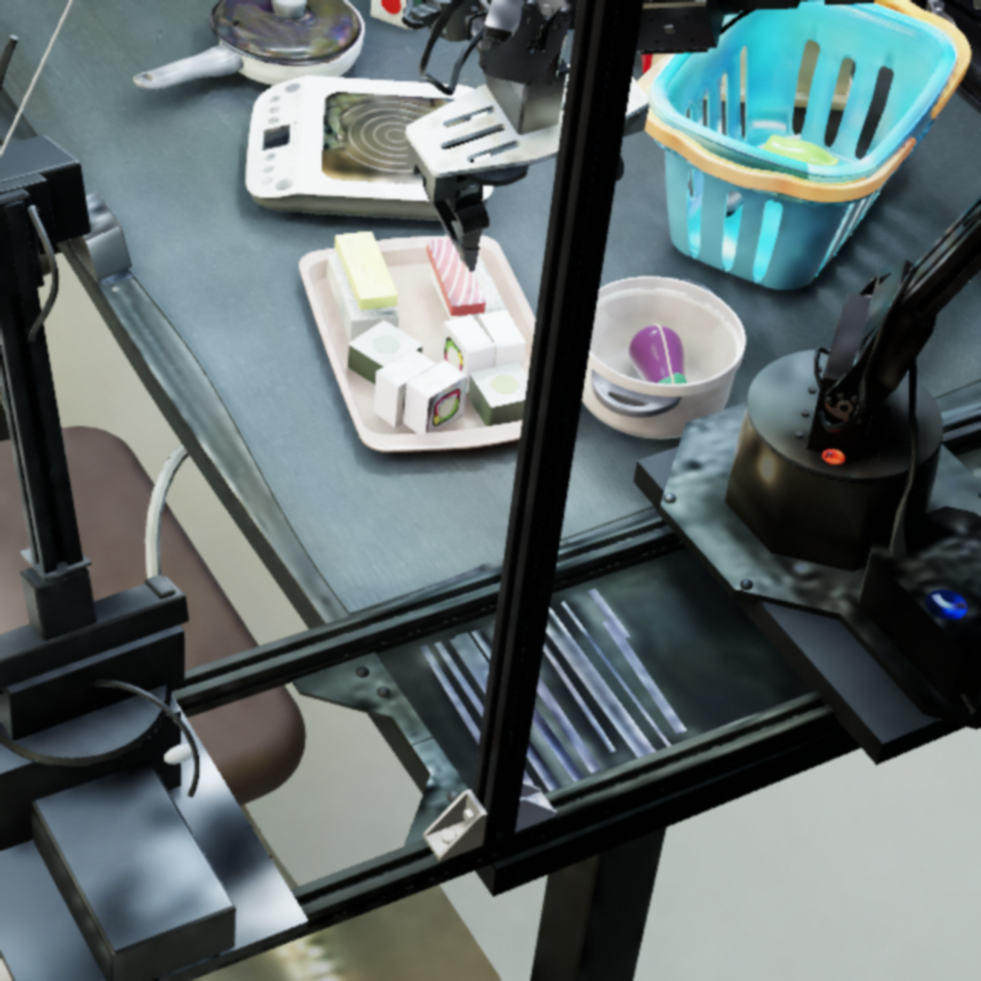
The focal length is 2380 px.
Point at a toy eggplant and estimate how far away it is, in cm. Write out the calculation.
Position in the image: (662, 365)
Opposite edges: (630, 356), (685, 353)
Apparent size = √((685 − 630)² + (356 − 353)²) = 55 px
Real size ≈ 3.8 cm
Depth = focal length × real size ÷ apparent size = 2380 × 3.8 ÷ 55 = 164.4 cm
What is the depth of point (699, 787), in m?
1.41
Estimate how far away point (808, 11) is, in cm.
183.8
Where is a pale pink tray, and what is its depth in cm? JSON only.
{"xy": [367, 422], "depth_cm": 161.2}
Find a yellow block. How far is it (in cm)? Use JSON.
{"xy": [371, 293], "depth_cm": 166.0}
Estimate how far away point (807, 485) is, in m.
1.46
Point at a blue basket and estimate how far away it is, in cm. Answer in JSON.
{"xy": [928, 60], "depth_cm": 179.8}
